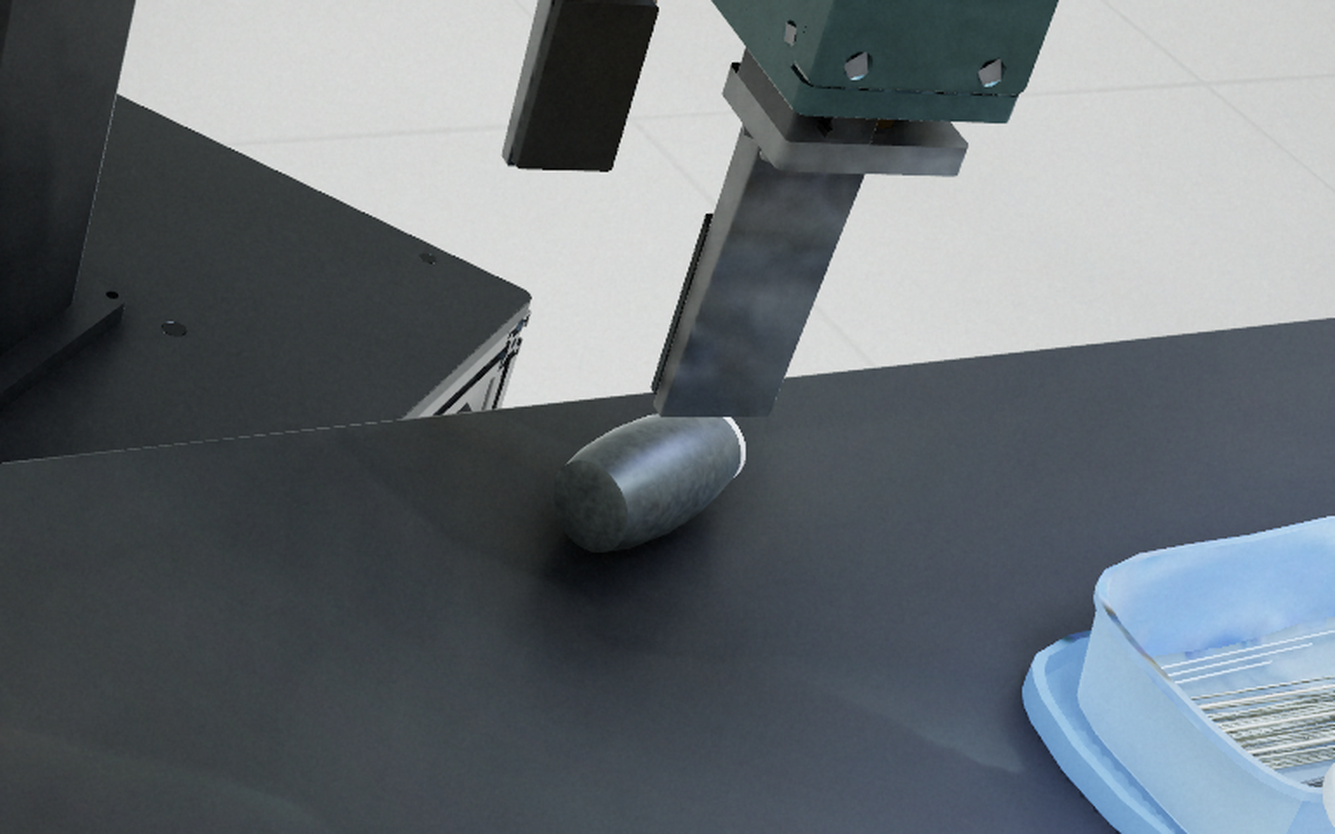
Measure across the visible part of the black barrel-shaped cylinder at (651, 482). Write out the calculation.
True size ≈ 2.6 cm
Endpoints: (628, 424), (671, 531)
Size in the image = √((671 − 628)² + (531 − 424)²) = 115 px
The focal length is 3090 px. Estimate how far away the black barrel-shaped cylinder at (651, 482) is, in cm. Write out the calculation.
Distance from the camera = focal length × true size / size in the image = 3090 × 2.6 / 115 = 69.9 cm
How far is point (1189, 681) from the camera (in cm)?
71.7
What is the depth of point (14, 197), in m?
1.393
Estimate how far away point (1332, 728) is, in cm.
71.3
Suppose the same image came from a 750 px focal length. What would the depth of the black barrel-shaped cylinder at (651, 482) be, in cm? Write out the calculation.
Distance from the camera = focal length × true size / size in the image = 750 × 2.6 / 115 = 17.0 cm
